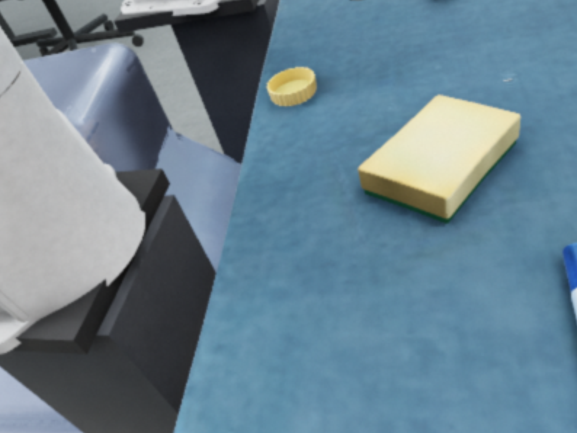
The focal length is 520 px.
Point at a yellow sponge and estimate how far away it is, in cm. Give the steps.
Location: (468, 146)
Edge pixels: (395, 204), (480, 104)
Span in pixels = sqrt((480 - 395)^2 + (204 - 104)^2) = 131 px
True span: about 9.9 cm
Distance from the camera = focal length * true span / span in pixels = 520 * 9.9 / 131 = 39.3 cm
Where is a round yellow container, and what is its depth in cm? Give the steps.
Location: (294, 82)
Edge pixels: (269, 92), (315, 81)
Span in pixels = sqrt((315 - 269)^2 + (92 - 81)^2) = 47 px
True span: about 4.4 cm
Distance from the camera = focal length * true span / span in pixels = 520 * 4.4 / 47 = 48.7 cm
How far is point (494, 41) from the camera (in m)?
0.48
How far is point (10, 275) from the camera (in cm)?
33.7
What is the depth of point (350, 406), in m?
0.28
